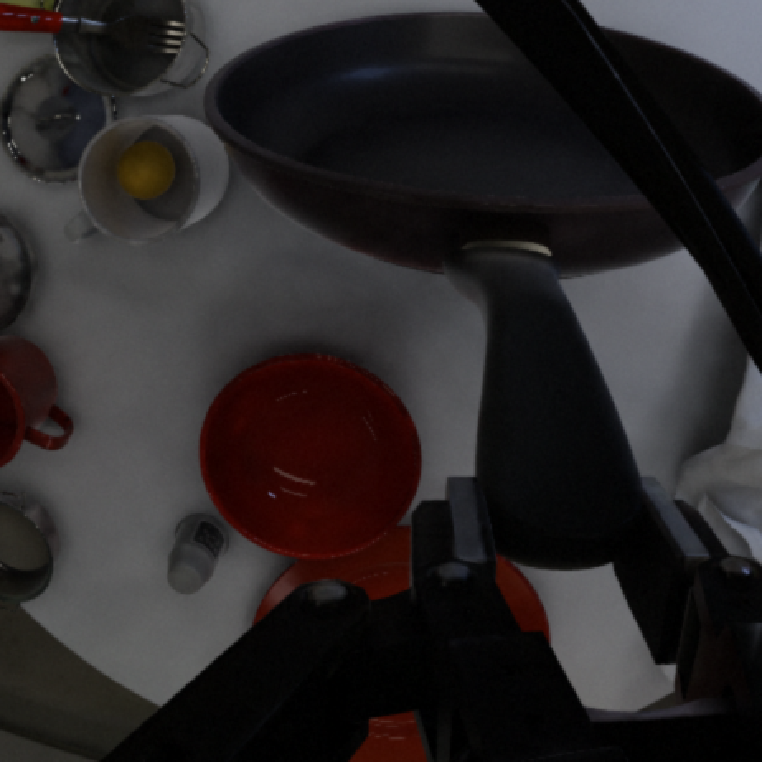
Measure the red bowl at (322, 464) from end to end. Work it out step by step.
True size ≈ 16.2 cm
Opposite edges: (199, 456), (421, 456)
Size in the image = 421 - 199 = 222 px
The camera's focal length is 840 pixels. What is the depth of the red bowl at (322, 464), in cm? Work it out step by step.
Distance from the camera = focal length × true size / size in the image = 840 × 16.2 / 222 = 61.3 cm
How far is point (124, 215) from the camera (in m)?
0.55
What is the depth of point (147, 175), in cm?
54.1
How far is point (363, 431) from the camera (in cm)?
64.6
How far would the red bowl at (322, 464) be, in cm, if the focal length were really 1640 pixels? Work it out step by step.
Distance from the camera = focal length × true size / size in the image = 1640 × 16.2 / 222 = 119.7 cm
